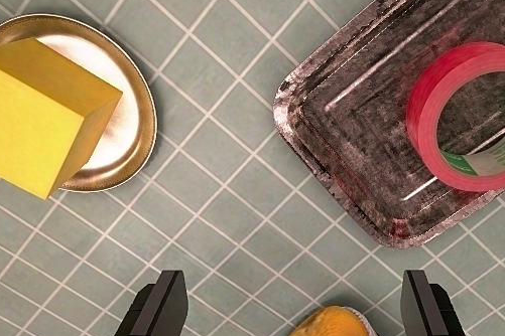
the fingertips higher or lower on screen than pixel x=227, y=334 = higher
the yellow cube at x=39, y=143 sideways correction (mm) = 169 left
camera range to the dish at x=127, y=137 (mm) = 358
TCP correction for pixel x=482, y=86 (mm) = 139 right, 35 up
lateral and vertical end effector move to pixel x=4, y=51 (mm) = 189 left, 67 up
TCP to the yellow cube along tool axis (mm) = 126
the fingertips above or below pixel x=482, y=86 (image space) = below
